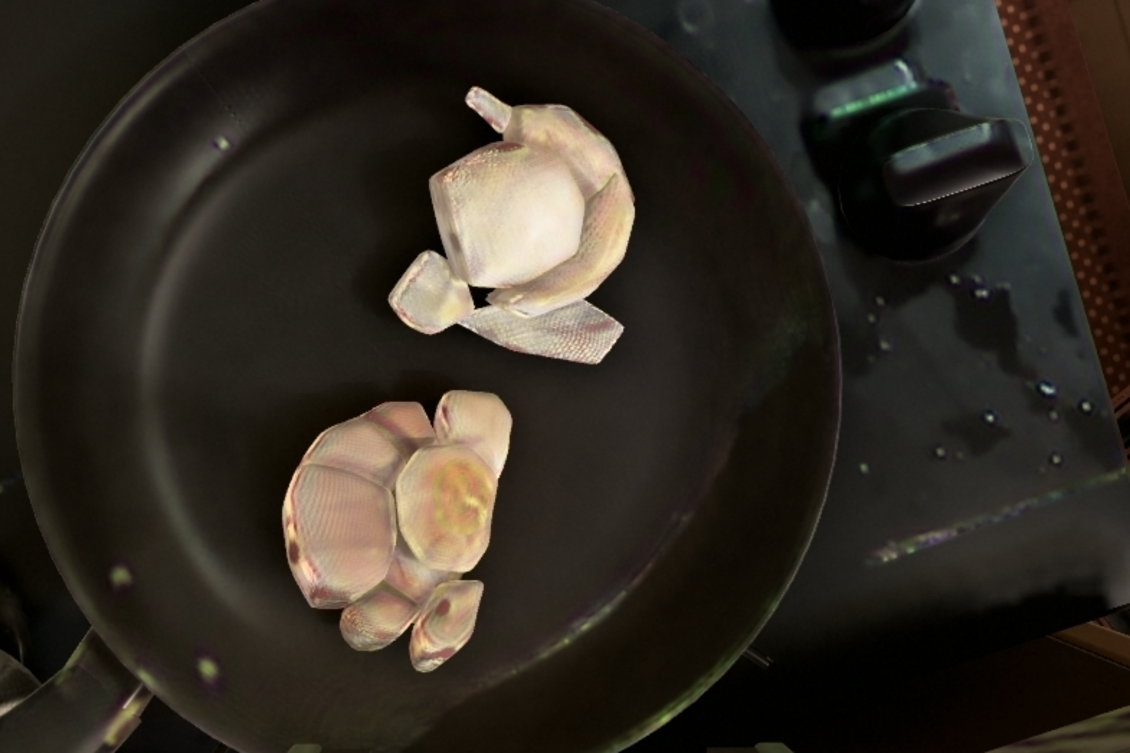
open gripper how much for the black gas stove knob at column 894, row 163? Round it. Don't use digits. four centimetres
